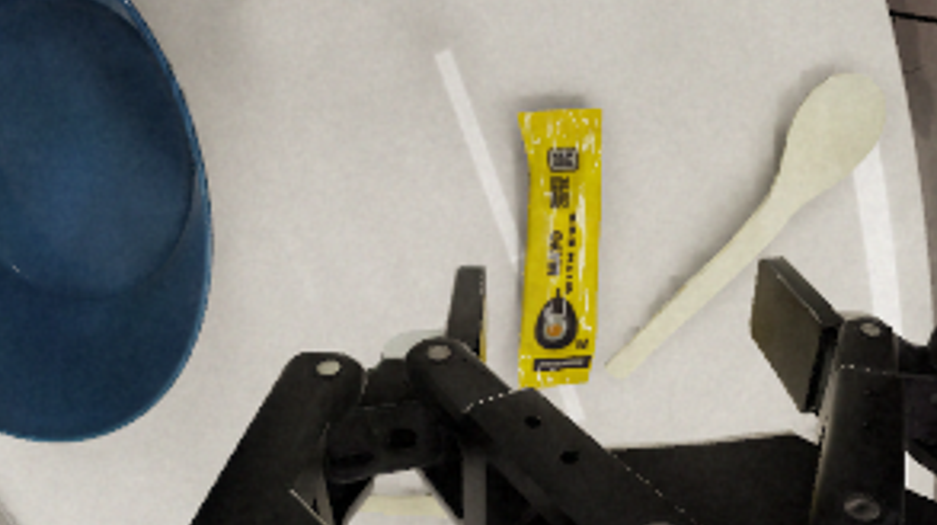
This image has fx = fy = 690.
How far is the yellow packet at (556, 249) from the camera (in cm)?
24.6
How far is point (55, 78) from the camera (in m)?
0.221
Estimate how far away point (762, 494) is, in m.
0.080
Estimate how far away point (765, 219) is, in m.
0.229
